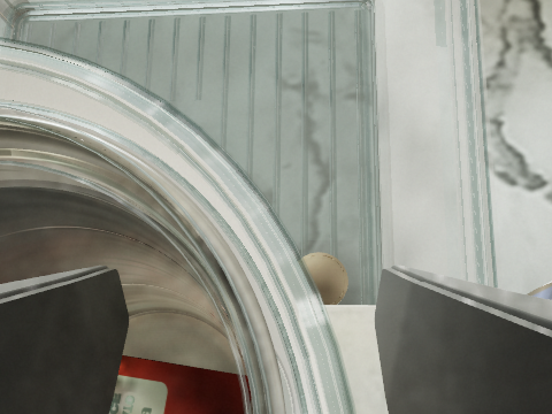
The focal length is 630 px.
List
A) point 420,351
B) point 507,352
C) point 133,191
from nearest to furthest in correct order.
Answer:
point 507,352 → point 420,351 → point 133,191

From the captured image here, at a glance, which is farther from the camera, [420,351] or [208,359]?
[208,359]

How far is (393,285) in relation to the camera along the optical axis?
7.9 cm

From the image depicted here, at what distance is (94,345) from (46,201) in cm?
4.6

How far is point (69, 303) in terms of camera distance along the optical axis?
2.64 inches

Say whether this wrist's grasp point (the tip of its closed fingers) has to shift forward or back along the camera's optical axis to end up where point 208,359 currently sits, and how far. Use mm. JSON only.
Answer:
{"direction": "forward", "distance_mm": 110}

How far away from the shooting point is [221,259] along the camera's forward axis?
3.22 inches

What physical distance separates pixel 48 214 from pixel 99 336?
50mm

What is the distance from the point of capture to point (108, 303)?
8.2cm

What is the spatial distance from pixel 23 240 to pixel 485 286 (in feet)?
0.338

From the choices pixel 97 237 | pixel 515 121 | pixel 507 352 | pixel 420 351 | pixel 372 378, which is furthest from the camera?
pixel 515 121

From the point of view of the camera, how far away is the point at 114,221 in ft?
0.383

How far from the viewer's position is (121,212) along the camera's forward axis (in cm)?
10.7

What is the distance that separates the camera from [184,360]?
20.0cm

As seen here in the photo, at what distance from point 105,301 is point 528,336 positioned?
0.182 ft

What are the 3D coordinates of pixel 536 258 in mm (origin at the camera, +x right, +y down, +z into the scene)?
(86, 17, 209)

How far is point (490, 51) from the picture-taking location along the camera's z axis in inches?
9.03

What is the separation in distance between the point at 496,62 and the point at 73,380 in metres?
0.202

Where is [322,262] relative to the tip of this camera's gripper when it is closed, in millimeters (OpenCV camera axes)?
(19, 6, 118)

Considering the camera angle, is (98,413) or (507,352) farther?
(98,413)

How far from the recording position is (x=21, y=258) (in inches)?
5.51

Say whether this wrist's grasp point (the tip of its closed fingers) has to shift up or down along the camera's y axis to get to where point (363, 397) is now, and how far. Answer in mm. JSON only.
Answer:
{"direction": "down", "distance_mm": 43}

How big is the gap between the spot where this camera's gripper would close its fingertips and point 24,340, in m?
0.039

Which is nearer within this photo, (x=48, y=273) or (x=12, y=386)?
(x=12, y=386)

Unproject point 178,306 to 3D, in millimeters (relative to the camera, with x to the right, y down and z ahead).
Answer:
(-30, 31, 195)

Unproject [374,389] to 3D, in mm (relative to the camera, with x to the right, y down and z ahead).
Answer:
(29, 53, 185)

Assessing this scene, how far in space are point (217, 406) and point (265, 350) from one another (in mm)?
112
